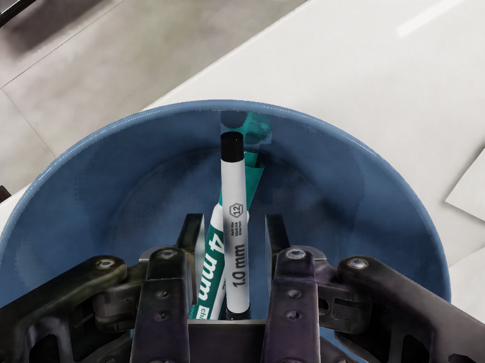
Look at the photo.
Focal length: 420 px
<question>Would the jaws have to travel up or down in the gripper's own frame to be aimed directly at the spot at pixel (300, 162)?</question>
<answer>Go up.</answer>
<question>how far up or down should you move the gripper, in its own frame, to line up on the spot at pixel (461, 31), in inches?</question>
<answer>Move the gripper 3.3 inches up.</answer>
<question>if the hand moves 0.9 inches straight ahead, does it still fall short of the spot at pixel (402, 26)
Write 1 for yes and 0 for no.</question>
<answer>1</answer>
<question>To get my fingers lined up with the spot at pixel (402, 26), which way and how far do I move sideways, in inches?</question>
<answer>3.0 inches right, roughly.</answer>
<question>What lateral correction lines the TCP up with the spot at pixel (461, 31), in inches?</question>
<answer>Close to 4.1 inches right.</answer>
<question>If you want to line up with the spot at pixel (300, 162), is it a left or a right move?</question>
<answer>Hmm, right.</answer>
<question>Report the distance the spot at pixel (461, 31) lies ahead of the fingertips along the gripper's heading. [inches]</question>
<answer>Roughly 1.5 inches.</answer>
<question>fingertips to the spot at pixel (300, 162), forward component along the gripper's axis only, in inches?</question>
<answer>Approx. 0.8 inches.</answer>
